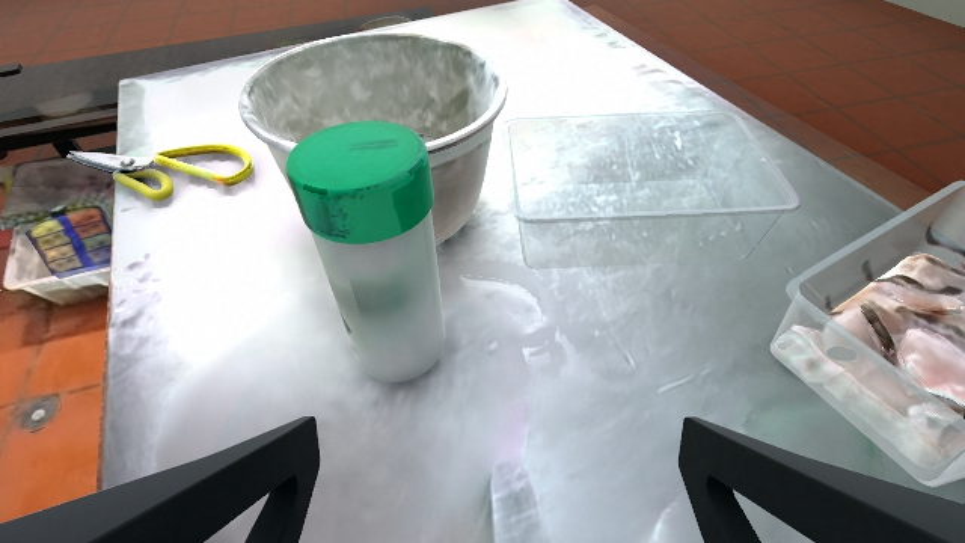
Before grasping the empty clear plastic box at (x=629, y=190), should you move the gripper right? (Y/N) Answer: Y.
Quick sanity check: is the surface at (x=474, y=156) closer than 500 millimeters to the end effector tips? (Y/N) Answer: Y.
Distance of the surface at (x=318, y=290) from the gripper fingertips (millimetres)? Answer: About 273 millimeters.
Shift the hand to face the green capped shaker at (x=406, y=272): how much over and up or down (millimetres)? Answer: 42 millimeters to the left, then 4 millimeters up.
How far is the empty clear plastic box at (x=629, y=190) from me, looking through this camera (millimetres)? Answer: About 432 millimeters.
Report the distance the green capped shaker at (x=406, y=272) lies ahead of the fingertips along the gripper's heading. (in millimetres) Answer: About 129 millimeters.
In which lateral direction, left or right, does the surface at (x=406, y=319) sit relative to the gripper? Answer: Left.
Give me the range from the camera to the surface at (x=406, y=319). (in millimetres) Answer: About 267 millimeters.
